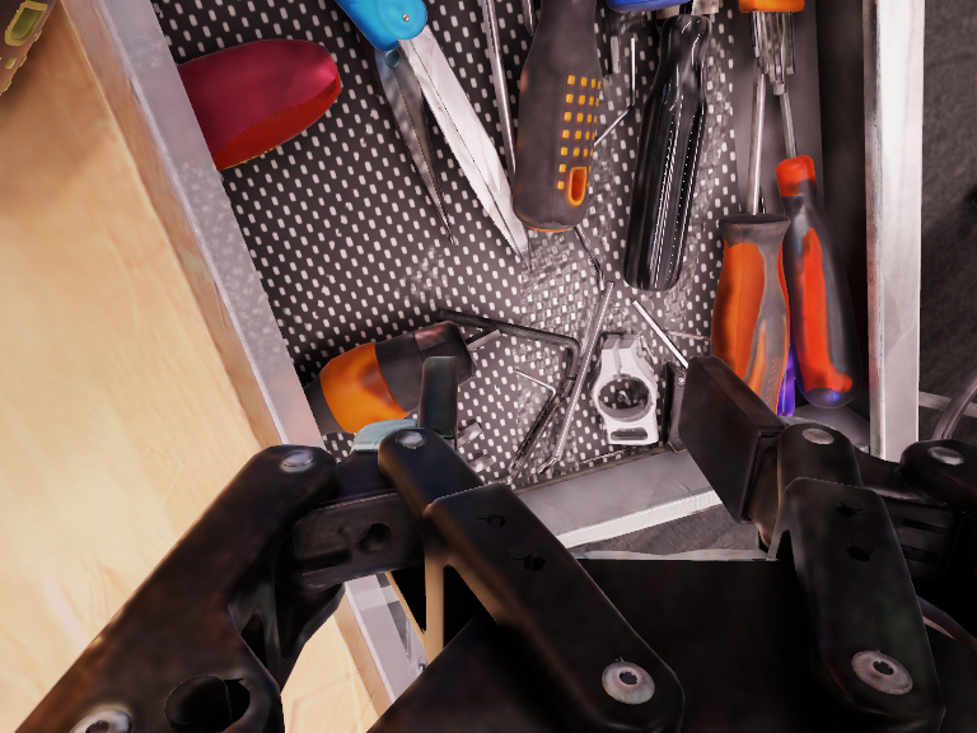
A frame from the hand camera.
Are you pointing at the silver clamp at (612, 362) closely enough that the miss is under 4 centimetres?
no
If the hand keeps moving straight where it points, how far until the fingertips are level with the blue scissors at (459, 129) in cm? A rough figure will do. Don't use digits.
thirteen centimetres
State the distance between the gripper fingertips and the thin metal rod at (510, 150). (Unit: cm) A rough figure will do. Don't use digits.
fourteen centimetres
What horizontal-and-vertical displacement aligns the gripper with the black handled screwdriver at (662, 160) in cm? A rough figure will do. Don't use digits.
six centimetres right, four centimetres up
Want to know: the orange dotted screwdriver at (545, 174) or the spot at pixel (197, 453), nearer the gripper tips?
the spot at pixel (197, 453)
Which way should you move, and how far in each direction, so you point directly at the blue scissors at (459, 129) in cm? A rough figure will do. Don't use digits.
two centimetres left, five centimetres up
